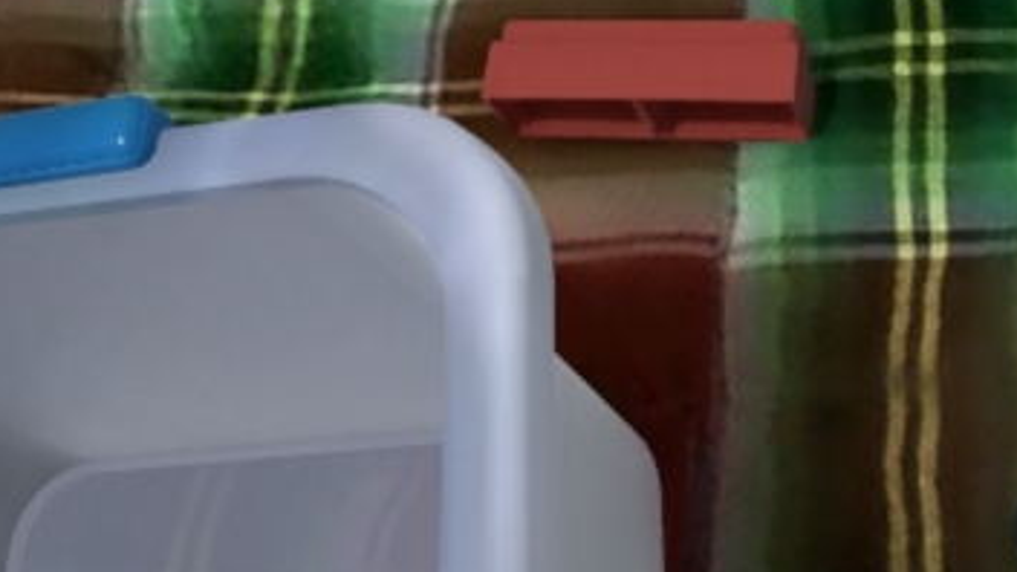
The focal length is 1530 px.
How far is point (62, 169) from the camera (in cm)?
20.3
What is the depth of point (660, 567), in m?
0.286
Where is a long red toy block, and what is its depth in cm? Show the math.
Location: (686, 79)
Edges: (482, 80), (814, 80)
Size in the image = 814 - 482 = 332 px
Actual size ~ 7.0 cm
Distance = focal length * actual size / size in the image = 1530 * 7.0 / 332 = 32.3 cm
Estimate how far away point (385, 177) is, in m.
0.194
